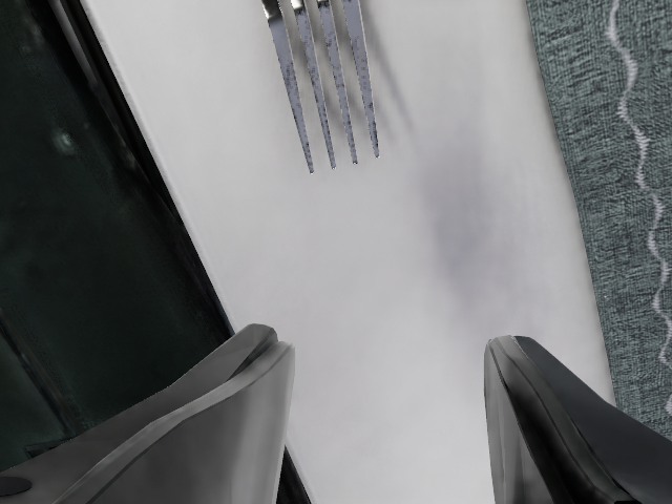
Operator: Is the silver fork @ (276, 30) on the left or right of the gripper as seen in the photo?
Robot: left
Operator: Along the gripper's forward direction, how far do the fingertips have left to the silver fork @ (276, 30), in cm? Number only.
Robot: 10.5
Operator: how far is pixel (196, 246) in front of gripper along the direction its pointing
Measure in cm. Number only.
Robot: 8.9
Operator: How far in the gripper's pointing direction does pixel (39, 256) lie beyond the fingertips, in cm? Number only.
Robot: 8.9
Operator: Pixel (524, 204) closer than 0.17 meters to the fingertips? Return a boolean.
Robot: True
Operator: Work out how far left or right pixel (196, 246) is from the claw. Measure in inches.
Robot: 2.3 left
